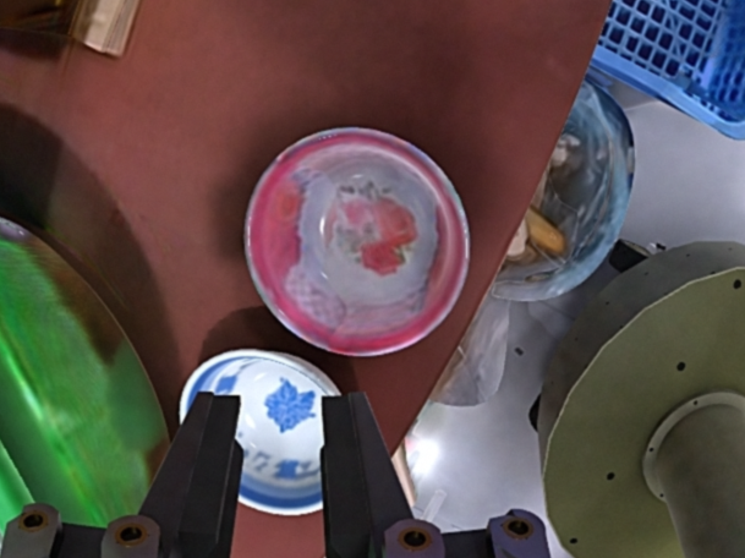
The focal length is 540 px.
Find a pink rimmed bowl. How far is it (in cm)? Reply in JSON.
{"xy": [378, 283], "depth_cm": 22.7}
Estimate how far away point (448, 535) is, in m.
0.091
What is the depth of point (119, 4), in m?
0.241
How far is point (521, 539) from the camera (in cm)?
8.2
